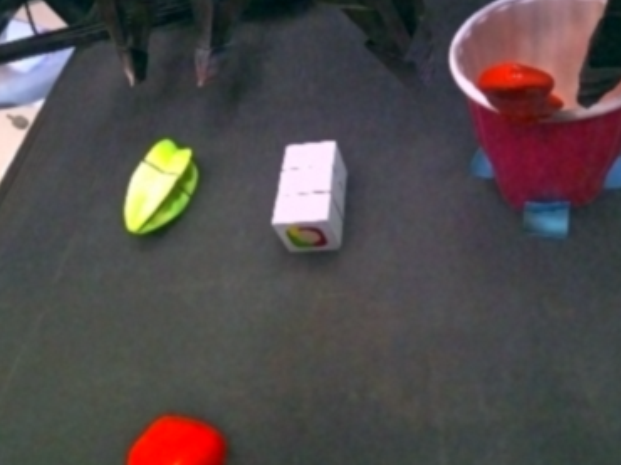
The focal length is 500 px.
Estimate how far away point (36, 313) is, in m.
0.378
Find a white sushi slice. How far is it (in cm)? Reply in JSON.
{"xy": [324, 225], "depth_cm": 31.7}
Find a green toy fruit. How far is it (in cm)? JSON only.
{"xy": [146, 183], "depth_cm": 38.3}
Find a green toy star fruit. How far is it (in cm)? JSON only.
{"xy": [172, 160], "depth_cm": 40.1}
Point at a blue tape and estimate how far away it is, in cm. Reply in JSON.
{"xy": [534, 214], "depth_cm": 31.2}
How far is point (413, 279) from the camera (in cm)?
31.1
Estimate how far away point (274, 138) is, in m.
0.427
